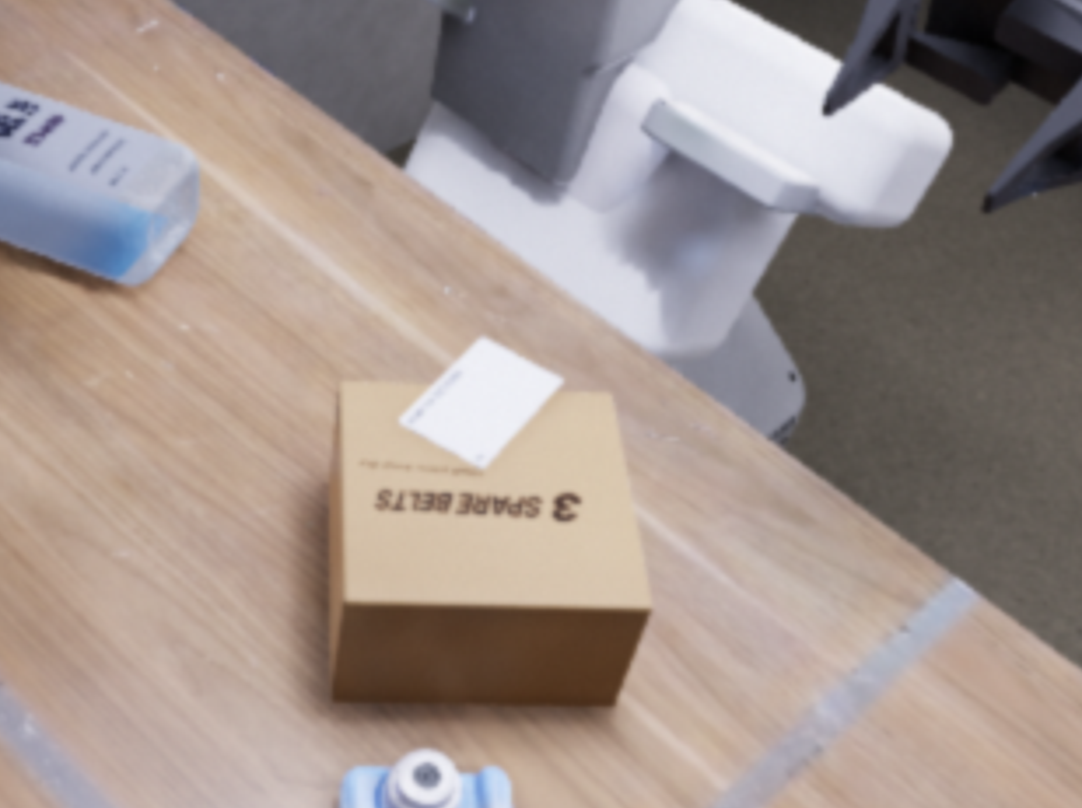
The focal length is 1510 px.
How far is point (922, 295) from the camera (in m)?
2.460
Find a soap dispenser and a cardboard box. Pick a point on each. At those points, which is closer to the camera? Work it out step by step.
Soap dispenser: pixel (78, 194), depth ≈ 91.7 cm
Cardboard box: pixel (432, 578), depth ≈ 72.6 cm
Compare the depths: 72.6 < 91.7
Answer: cardboard box
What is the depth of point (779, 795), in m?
0.773
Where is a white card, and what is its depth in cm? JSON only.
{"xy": [460, 410], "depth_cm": 80.6}
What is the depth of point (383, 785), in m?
0.719
